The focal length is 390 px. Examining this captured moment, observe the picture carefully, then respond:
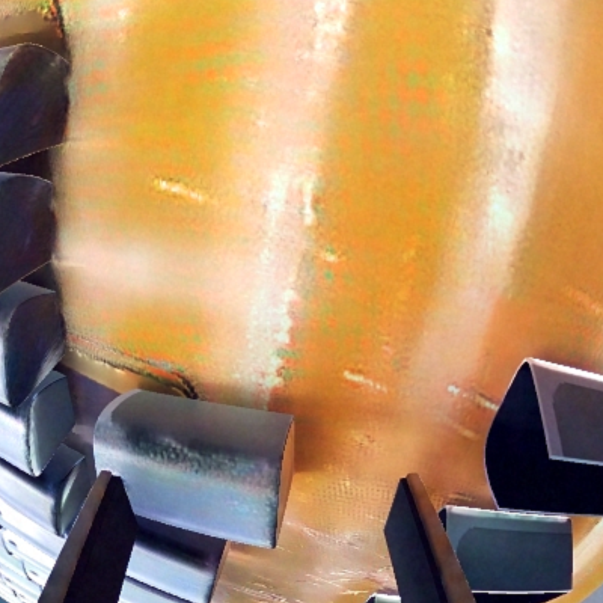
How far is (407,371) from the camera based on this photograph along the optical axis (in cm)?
11.6

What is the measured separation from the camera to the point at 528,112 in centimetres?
8.4

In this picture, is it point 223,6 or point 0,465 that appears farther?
point 0,465

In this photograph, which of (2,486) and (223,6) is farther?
(2,486)

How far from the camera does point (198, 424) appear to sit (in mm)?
114

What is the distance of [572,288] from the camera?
98mm

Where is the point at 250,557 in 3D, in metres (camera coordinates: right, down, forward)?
(-0.024, 0.129, 0.166)

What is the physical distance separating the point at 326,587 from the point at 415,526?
0.387 feet

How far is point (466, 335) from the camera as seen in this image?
10.9 cm

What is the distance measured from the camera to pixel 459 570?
76mm

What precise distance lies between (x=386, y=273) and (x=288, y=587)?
7.07 inches

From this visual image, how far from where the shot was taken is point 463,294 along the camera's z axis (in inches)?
4.12

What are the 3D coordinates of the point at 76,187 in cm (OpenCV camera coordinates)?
(-7.4, -3.9, 11.0)

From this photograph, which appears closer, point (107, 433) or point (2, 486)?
point (107, 433)

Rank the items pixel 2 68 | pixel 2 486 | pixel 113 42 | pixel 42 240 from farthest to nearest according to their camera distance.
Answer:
pixel 2 486, pixel 42 240, pixel 113 42, pixel 2 68

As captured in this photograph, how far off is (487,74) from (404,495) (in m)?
0.121

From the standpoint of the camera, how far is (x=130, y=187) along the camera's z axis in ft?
0.354

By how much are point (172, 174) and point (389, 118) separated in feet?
0.204

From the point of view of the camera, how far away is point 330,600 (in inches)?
6.82

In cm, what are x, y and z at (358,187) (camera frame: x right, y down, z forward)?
(1.5, -3.0, 9.9)

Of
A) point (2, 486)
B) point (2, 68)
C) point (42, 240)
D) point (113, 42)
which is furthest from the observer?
point (2, 486)

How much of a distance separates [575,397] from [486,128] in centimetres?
7.9

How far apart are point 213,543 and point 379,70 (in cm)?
17.8
